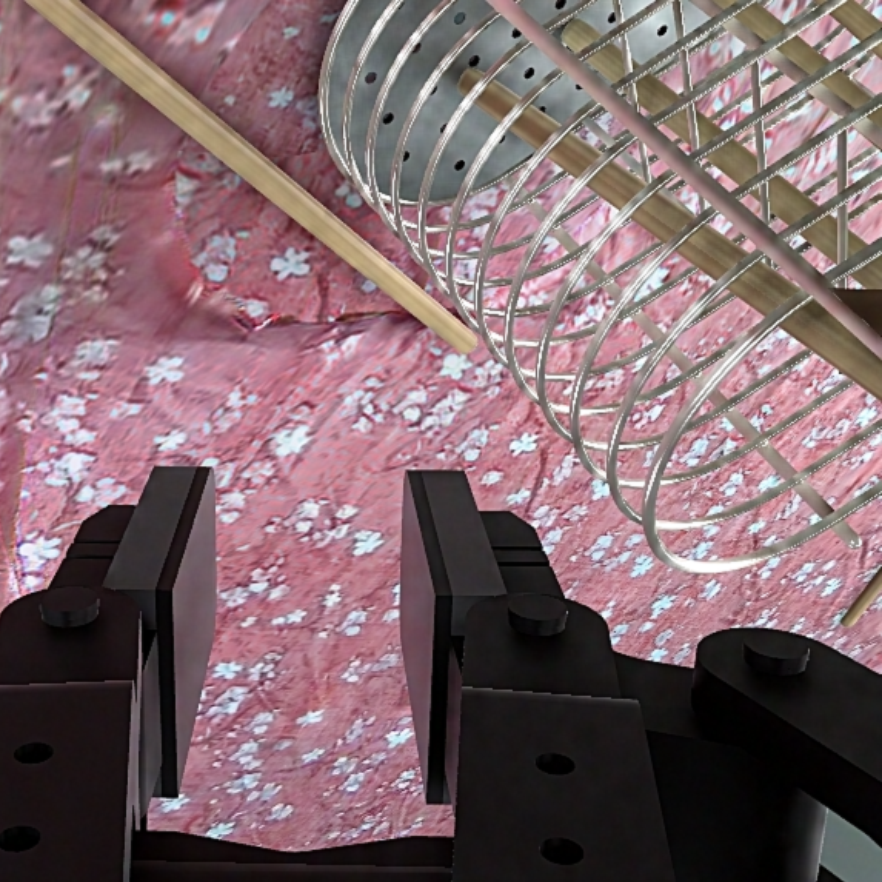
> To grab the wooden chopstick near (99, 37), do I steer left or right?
left
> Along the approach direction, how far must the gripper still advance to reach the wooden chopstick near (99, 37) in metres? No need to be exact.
~0.14 m
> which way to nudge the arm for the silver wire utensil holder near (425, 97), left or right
right
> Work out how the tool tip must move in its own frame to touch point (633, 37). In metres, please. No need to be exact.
right by 0.08 m, then up by 0.05 m, then forward by 0.21 m
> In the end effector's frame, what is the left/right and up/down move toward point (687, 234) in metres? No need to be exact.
right by 0.06 m, then up by 0.02 m
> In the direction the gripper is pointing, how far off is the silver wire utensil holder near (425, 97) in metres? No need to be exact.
~0.14 m
